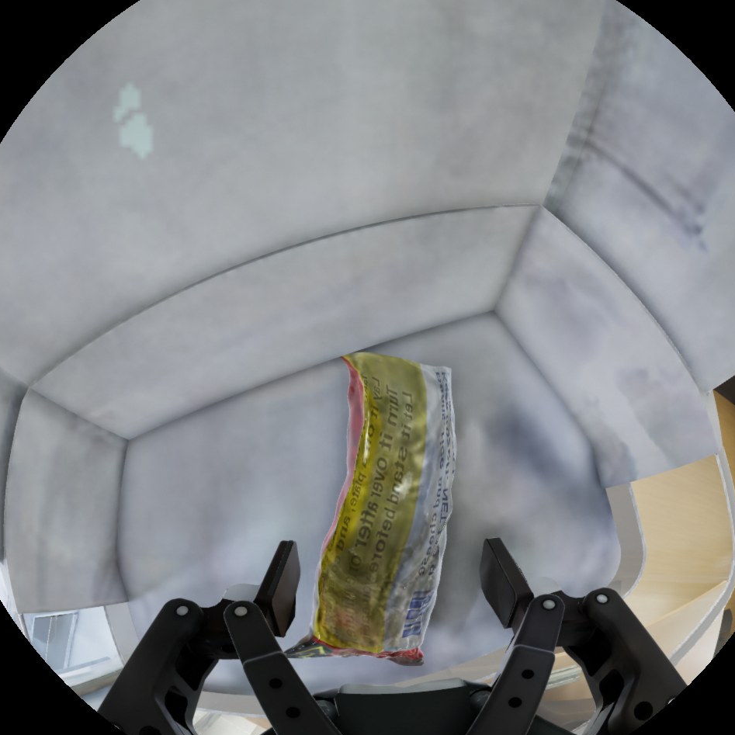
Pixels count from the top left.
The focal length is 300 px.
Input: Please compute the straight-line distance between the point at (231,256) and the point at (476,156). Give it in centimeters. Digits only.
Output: 10.7
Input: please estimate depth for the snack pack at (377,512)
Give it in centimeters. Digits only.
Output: 12.1
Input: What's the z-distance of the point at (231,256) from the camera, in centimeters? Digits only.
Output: 10.6
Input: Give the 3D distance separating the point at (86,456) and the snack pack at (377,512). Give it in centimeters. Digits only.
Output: 18.4
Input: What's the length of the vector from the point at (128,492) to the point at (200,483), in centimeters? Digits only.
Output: 6.6
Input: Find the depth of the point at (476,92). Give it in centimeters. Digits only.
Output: 7.2
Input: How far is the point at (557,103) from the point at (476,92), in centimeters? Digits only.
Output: 4.3
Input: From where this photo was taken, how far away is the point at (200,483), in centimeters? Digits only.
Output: 15.8
